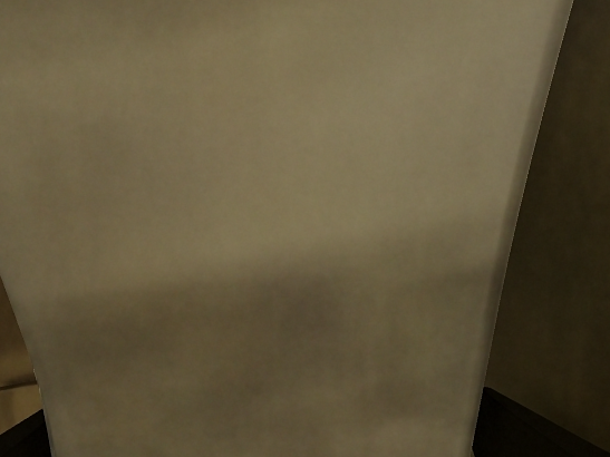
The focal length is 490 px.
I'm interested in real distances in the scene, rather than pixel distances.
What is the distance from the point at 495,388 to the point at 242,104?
114mm

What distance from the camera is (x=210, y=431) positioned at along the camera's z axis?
89 millimetres

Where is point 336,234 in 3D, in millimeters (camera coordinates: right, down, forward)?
(5, 1, 76)

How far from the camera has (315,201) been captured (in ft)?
0.24

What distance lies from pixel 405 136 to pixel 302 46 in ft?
0.07

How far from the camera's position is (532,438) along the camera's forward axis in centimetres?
9.0

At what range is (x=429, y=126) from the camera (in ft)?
0.23

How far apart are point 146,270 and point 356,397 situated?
0.04m

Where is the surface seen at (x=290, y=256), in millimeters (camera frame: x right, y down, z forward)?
(-2, 4, 76)

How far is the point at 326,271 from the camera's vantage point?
0.08 meters

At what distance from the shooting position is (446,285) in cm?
8.5

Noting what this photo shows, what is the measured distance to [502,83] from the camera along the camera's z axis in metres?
0.07

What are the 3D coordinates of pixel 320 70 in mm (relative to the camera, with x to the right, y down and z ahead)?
(2, -21, 63)

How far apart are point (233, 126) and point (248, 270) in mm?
23

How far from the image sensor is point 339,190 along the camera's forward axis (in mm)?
73

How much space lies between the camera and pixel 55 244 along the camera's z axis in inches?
2.66

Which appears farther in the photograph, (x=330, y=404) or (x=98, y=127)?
(x=330, y=404)

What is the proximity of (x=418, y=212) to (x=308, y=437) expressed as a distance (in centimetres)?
4.8

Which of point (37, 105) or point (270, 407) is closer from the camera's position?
point (37, 105)

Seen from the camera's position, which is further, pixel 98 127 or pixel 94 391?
pixel 94 391
